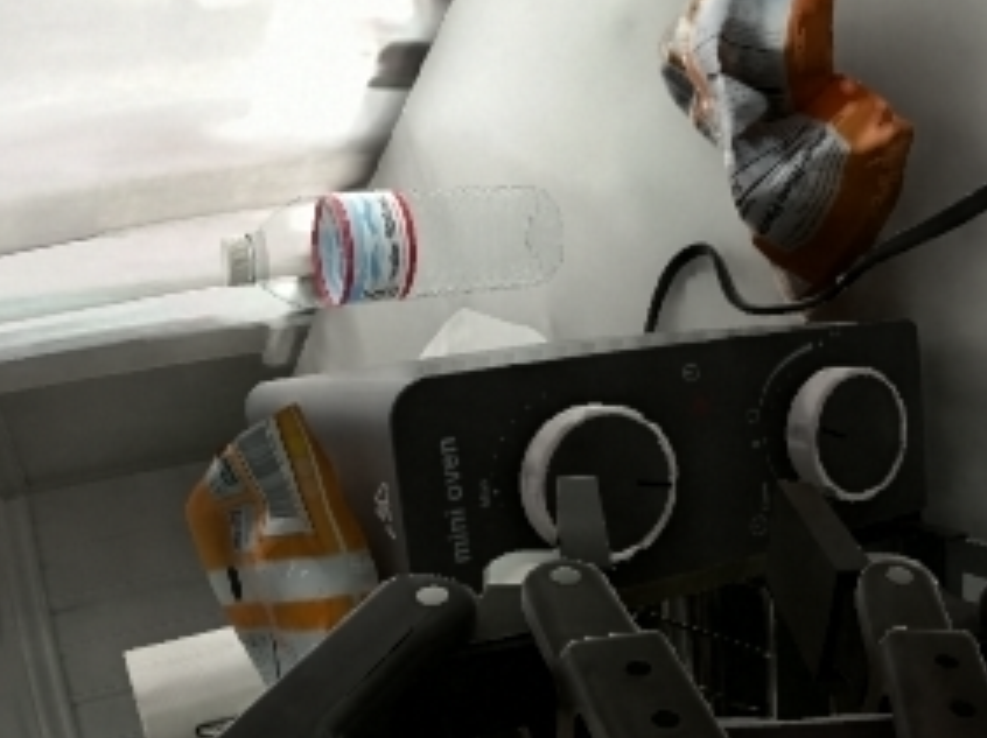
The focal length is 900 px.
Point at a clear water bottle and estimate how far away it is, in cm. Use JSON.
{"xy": [386, 246], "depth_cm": 45.6}
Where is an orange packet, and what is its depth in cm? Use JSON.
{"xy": [820, 183], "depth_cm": 28.1}
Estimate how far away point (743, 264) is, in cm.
39.1
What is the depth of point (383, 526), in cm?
24.9
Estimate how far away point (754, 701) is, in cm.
40.4
